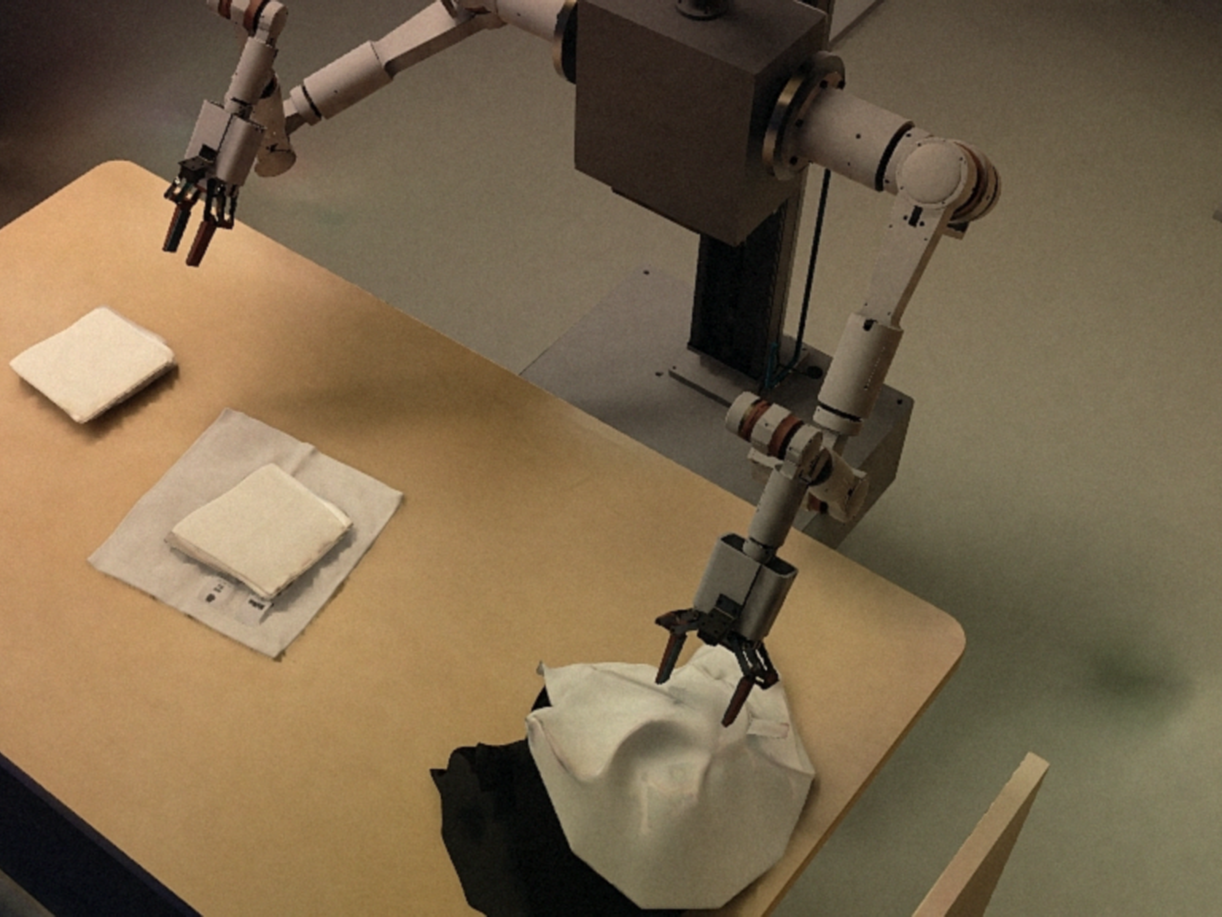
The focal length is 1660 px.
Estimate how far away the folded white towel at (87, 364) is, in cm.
239.8
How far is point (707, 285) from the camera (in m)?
2.673
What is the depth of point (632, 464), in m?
2.198
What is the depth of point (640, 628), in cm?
202.2
